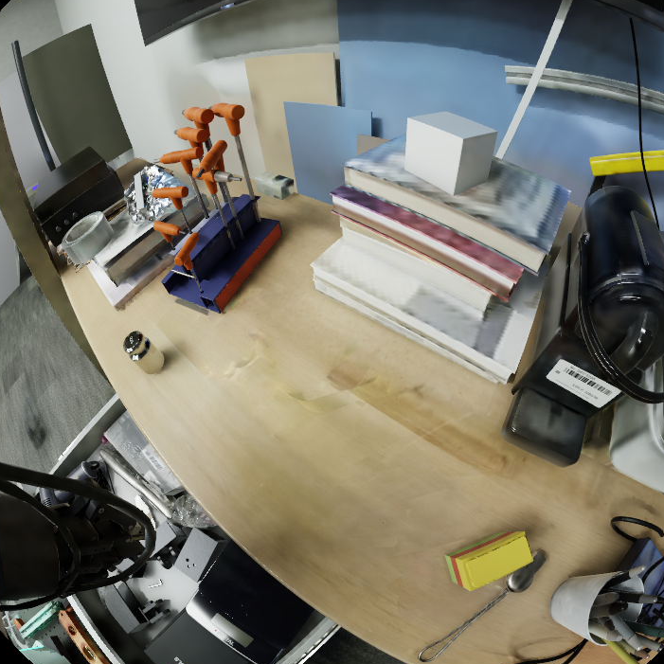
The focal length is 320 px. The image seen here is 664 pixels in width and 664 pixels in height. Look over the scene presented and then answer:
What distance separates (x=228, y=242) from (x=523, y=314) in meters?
0.437

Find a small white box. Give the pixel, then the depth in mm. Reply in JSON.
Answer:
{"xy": [457, 153], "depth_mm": 243}

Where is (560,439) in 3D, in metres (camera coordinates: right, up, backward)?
(0.241, -0.117, -0.262)

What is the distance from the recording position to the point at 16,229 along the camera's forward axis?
0.423 metres

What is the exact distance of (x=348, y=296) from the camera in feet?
1.308

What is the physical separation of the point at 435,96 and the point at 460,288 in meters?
0.534

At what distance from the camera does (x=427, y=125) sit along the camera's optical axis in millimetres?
249

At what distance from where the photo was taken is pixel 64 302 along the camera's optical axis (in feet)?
2.006

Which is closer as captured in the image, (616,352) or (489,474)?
(616,352)

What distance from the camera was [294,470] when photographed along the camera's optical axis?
1.040 ft

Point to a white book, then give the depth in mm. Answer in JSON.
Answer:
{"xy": [404, 303], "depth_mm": 351}

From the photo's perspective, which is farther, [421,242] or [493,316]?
[493,316]

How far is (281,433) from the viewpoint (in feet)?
1.123

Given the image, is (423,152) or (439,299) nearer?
(423,152)

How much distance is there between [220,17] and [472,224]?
1.168 metres

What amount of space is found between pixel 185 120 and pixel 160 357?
1.464 m

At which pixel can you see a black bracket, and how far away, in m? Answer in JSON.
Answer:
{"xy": [207, 550], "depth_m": 0.348}

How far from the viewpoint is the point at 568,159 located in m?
0.454

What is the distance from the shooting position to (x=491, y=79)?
44.0 cm

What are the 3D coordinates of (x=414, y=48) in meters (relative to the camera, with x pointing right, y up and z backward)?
(0.178, 0.621, -0.482)
